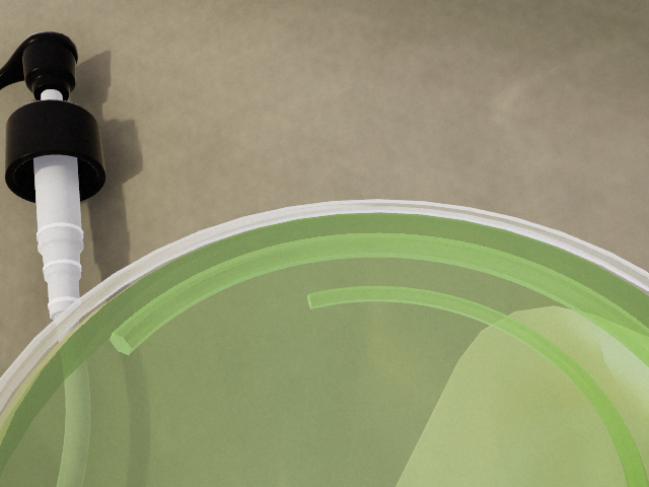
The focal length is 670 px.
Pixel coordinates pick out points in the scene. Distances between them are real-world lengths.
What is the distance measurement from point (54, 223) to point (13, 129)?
0.036m

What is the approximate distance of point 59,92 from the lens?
0.235 meters

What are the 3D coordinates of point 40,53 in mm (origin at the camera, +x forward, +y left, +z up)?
(234, 99, 66)

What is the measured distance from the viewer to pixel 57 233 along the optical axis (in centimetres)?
20.3

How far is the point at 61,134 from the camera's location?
212 millimetres

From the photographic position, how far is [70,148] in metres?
0.210

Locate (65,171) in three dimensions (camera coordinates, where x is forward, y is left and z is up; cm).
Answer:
(21.5, 8.3, 2.3)

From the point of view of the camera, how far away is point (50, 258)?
201mm

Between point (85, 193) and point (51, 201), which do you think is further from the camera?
point (85, 193)

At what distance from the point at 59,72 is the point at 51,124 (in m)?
0.032

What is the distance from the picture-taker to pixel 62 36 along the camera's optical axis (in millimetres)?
240

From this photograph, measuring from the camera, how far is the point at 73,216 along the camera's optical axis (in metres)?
0.209

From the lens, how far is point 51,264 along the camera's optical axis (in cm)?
20.0

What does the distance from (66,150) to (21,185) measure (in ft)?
0.084

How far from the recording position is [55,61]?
0.769 feet

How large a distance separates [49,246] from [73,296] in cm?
1.8

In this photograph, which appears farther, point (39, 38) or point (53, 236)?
point (39, 38)

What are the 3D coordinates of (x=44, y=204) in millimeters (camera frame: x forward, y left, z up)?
(209, 87, 12)
